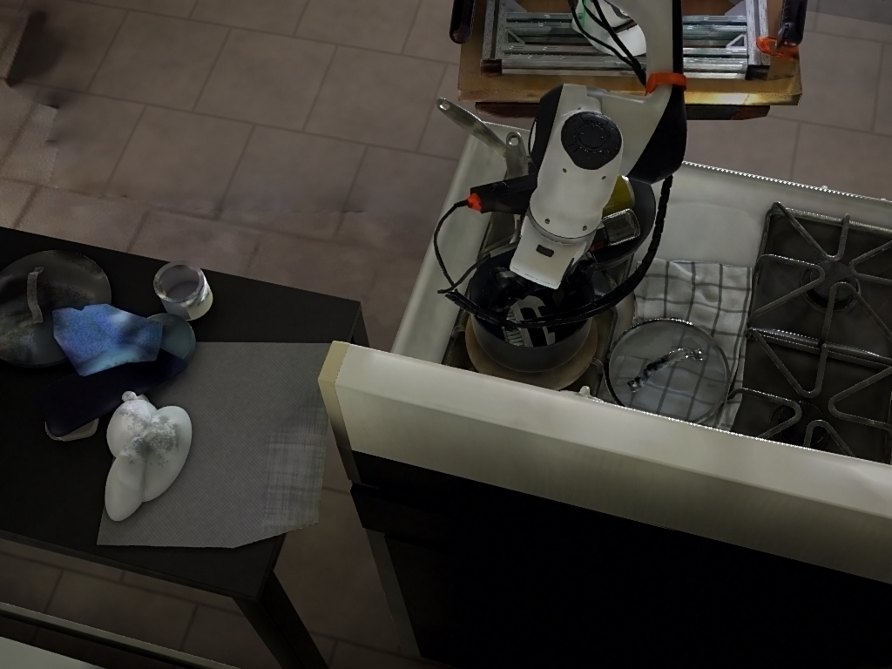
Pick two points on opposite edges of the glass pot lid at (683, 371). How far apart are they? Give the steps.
Actual size ≈ 16.8 cm
Edges: (608, 353), (729, 382)
Size in pixels = √((729 - 608)² + (382 - 353)²) = 124 px
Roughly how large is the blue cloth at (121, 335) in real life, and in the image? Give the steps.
Actual size ≈ 16.3 cm
Edges: (58, 344), (161, 331)
Size in pixels = √((161 - 58)² + (344 - 331)²) = 104 px
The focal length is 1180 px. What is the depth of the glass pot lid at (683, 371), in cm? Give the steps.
Distance = focal length · actual size / size in pixels = 1180 · 16.8 / 124 = 159.9 cm
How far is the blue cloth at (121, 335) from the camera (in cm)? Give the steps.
Distance = focal length · actual size / size in pixels = 1180 · 16.3 / 104 = 184.9 cm
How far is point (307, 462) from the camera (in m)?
1.780
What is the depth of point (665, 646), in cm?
179.1
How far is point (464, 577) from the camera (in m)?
1.785
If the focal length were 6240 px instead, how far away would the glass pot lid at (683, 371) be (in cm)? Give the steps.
Distance = focal length · actual size / size in pixels = 6240 · 16.8 / 124 = 845.4 cm
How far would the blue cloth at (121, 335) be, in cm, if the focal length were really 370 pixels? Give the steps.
Distance = focal length · actual size / size in pixels = 370 · 16.3 / 104 = 58.0 cm
